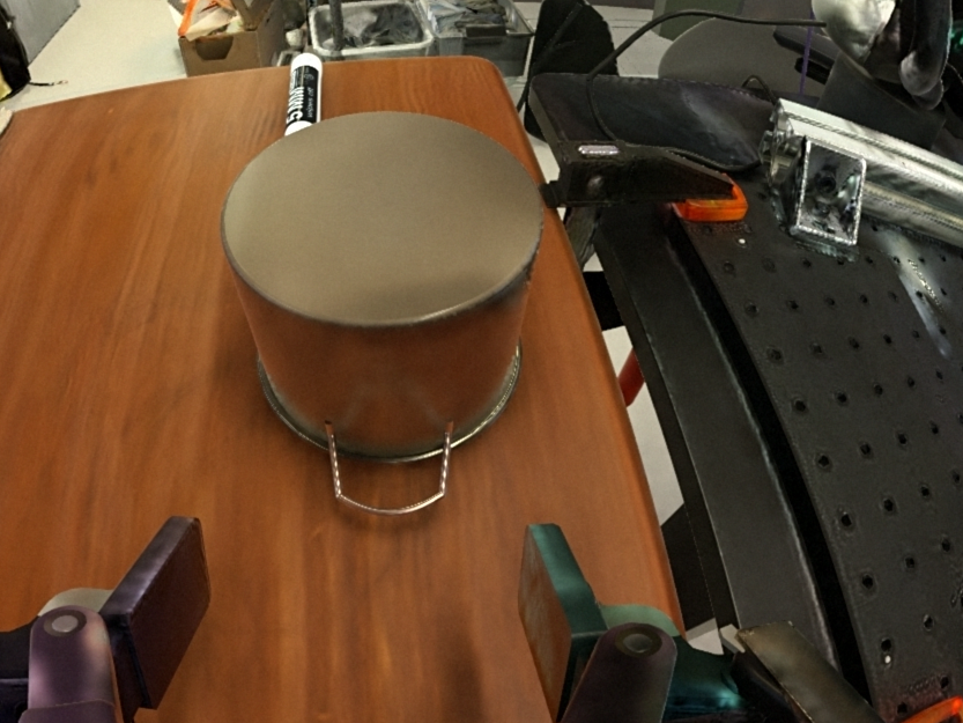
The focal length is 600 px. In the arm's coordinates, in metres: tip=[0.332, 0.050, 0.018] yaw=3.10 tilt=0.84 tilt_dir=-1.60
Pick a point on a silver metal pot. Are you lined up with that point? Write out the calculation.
Silver metal pot: at (384, 286)
Spot straight below the gripper: (376, 599)
Error right in the image ≈ 0.004 m
Error up in the image ≈ 0.057 m
Image right, in the arm's axes = (cos(yaw), sin(yaw)) = (cos(3.10), sin(3.10)) = (-0.999, 0.042)
Image up, in the arm's axes = (-sin(yaw), cos(yaw)) = (-0.042, -0.999)
Move = error right · image right + error up · image up = 0.004 · (-0.999, 0.042) + 0.057 · (-0.042, -0.999) = (-0.006, -0.057) m
Goal = tip + move = (0.332, 0.050) + (-0.006, -0.057) = (0.326, -0.007) m
Length of the move = √((-0.006)² + (-0.057)²) = 0.057 m
Lined up (within 0.02 m)? 0.057 ≥ 0.02, so no
